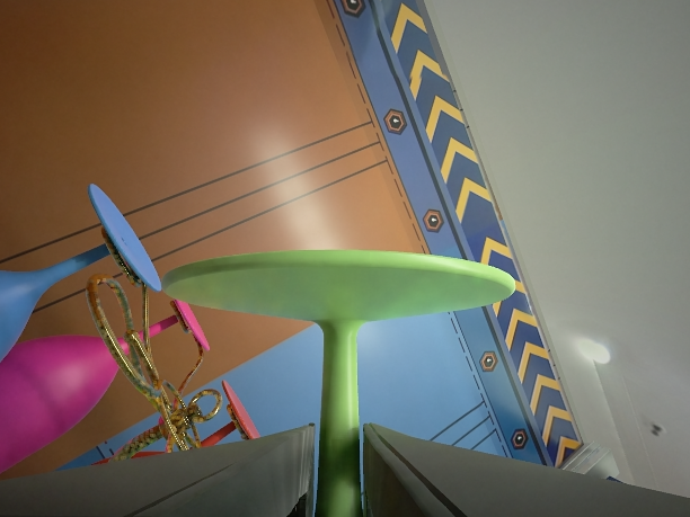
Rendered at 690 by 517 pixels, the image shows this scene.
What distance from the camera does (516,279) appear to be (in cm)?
80.5

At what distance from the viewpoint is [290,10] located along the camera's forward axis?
2.062 feet

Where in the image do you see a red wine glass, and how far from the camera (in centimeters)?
(239, 409), 34.3 centimeters

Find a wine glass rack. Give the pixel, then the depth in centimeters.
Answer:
(176, 426), 23.3 centimeters

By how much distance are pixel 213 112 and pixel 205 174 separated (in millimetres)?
97

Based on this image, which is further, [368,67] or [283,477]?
[368,67]

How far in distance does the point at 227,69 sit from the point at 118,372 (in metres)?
0.48

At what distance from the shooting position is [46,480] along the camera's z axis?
28mm

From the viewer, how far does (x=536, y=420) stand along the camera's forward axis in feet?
2.72

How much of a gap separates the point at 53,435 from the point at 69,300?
30.2cm

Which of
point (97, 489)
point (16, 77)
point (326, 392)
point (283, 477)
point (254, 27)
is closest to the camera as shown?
point (97, 489)

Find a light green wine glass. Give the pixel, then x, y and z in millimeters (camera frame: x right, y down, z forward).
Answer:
(318,290), at (-4, 5, 62)

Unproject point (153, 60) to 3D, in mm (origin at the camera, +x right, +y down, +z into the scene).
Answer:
(-277, -289, 554)

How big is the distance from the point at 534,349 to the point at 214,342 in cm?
66.6

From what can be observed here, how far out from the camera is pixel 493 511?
20mm

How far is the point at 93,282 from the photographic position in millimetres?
148

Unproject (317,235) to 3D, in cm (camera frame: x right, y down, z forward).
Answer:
(-4.7, -3.9, 64.8)

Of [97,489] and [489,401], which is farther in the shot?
[489,401]

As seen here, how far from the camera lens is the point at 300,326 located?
0.64 m

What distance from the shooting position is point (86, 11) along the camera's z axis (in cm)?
52.2
